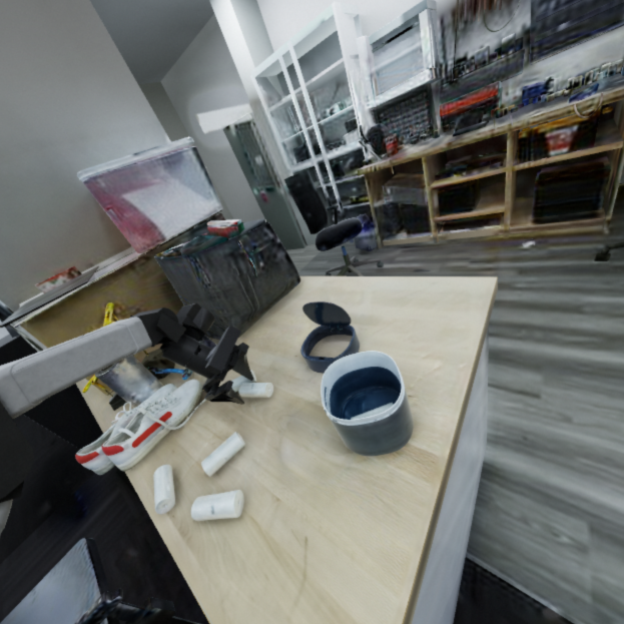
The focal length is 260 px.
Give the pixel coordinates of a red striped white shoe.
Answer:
(141, 428)

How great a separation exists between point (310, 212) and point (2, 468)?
224.0cm

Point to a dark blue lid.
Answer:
(327, 313)

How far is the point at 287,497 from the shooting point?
0.422m

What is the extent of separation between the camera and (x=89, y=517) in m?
1.579

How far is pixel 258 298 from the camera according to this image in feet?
2.898

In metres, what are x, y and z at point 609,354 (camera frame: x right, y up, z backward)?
(1.418, -0.198, -1.221)

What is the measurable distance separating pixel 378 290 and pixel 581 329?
137.0 cm

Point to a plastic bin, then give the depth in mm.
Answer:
[152,183], 979 mm

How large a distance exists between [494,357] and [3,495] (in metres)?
1.762

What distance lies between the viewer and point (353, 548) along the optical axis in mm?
342

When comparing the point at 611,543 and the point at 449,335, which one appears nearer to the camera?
the point at 449,335

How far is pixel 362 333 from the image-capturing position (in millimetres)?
670

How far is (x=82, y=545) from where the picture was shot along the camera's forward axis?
513 mm

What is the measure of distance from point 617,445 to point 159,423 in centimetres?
156.2

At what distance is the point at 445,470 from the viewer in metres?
0.373

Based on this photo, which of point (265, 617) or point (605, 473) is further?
point (605, 473)

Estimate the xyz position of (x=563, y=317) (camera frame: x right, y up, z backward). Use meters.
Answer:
(1.438, -0.026, -1.464)

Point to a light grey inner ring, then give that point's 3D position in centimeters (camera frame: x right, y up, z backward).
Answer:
(327, 380), at (2.7, -12.1, -46.5)

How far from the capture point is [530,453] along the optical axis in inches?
40.99

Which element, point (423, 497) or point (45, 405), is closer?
point (423, 497)
